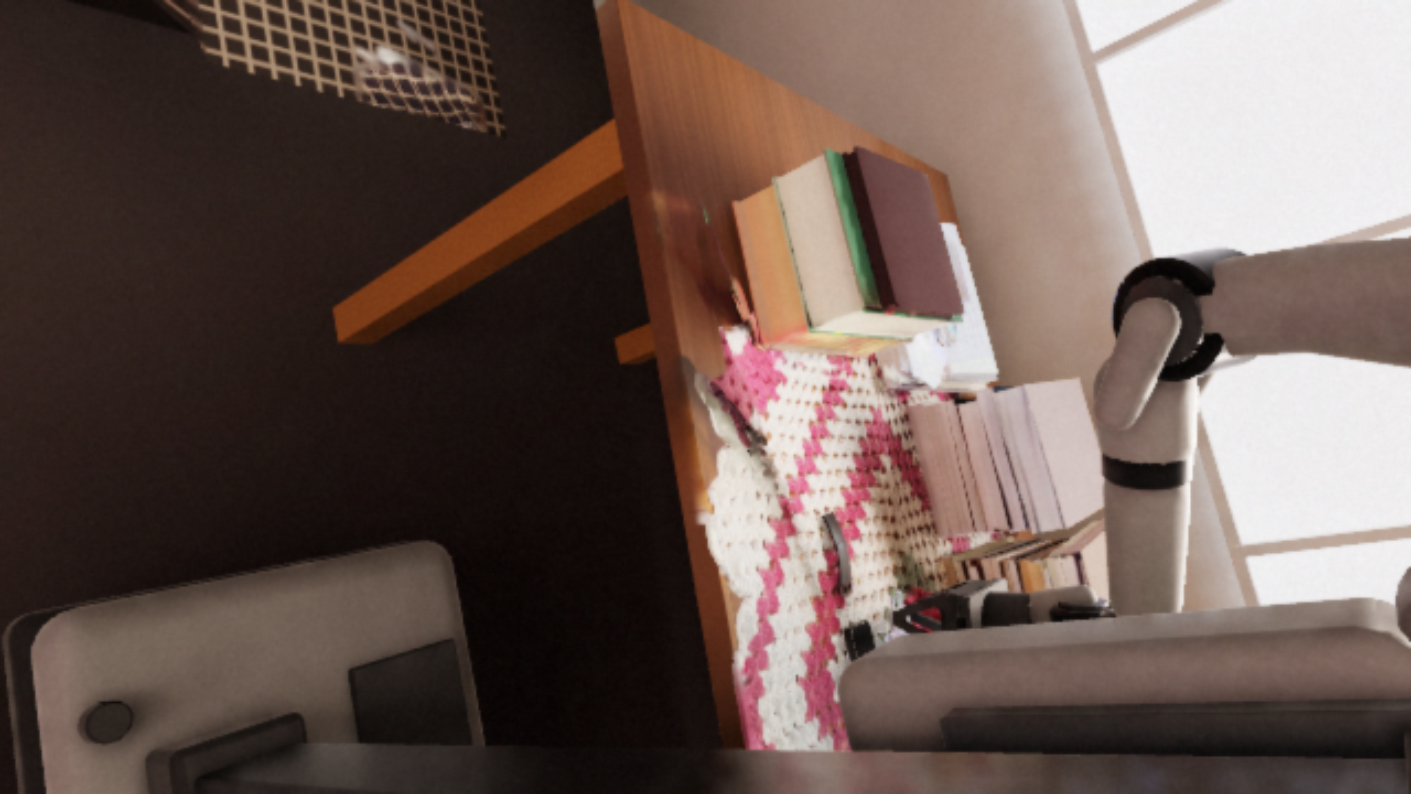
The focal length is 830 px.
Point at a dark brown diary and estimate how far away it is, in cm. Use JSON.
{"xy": [902, 221], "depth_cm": 84.6}
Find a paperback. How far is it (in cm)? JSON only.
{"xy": [1070, 457], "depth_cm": 102.8}
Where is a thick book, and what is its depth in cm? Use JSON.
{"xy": [845, 294], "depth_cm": 78.9}
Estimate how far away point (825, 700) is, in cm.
79.4
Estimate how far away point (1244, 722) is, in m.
0.355
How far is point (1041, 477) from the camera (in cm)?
96.3
